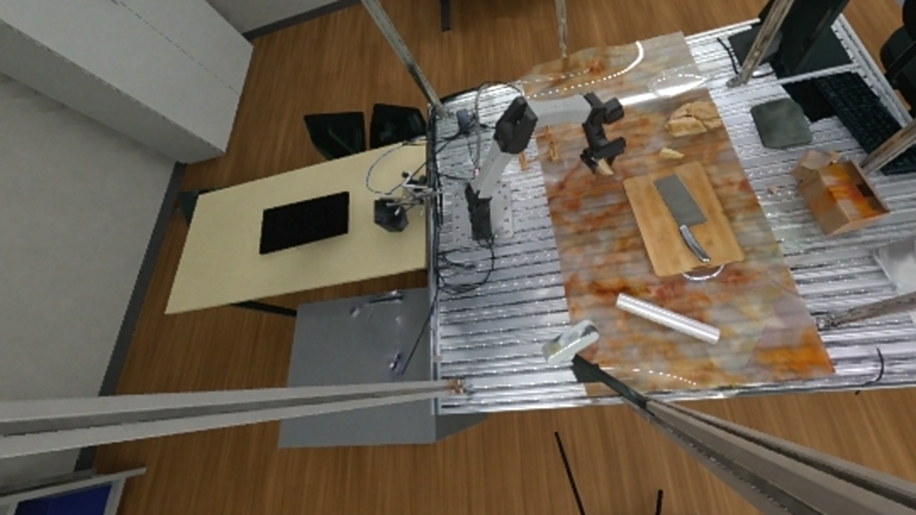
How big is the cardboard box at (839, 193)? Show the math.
Physical span ~ 18.8 cm
Edges: (823, 166), (860, 228)
Span in the image = sqrt((860 - 823)**2 + (228 - 166)**2) = 72 px
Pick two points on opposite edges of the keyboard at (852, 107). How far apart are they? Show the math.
Physical span ~ 12.5 cm
Edges: (839, 119), (873, 91)
Span in the image = sqrt((873 - 839)**2 + (119 - 91)**2) = 44 px
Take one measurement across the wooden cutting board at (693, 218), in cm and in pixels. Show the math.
Physical span ~ 24.6 cm
Edges: (641, 238), (722, 208)
Span in the image = sqrt((722 - 641)**2 + (238 - 208)**2) = 86 px
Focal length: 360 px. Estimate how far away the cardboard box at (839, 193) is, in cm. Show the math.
Distance = focal length * physical span / span in the image = 360 * 18.8 / 72 = 94.0 cm
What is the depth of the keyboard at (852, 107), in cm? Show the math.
Distance = focal length * physical span / span in the image = 360 * 12.5 / 44 = 102.3 cm
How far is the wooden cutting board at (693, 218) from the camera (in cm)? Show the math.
Distance = focal length * physical span / span in the image = 360 * 24.6 / 86 = 103.0 cm
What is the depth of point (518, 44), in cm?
256.4
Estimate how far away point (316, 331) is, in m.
1.42
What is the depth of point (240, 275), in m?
1.51
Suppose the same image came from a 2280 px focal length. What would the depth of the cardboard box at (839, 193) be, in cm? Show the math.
Distance = focal length * physical span / span in the image = 2280 * 18.8 / 72 = 595.3 cm
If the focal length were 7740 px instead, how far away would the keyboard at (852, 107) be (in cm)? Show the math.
Distance = focal length * physical span / span in the image = 7740 * 12.5 / 44 = 2198.9 cm
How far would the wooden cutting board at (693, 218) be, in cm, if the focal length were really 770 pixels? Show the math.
Distance = focal length * physical span / span in the image = 770 * 24.6 / 86 = 220.3 cm
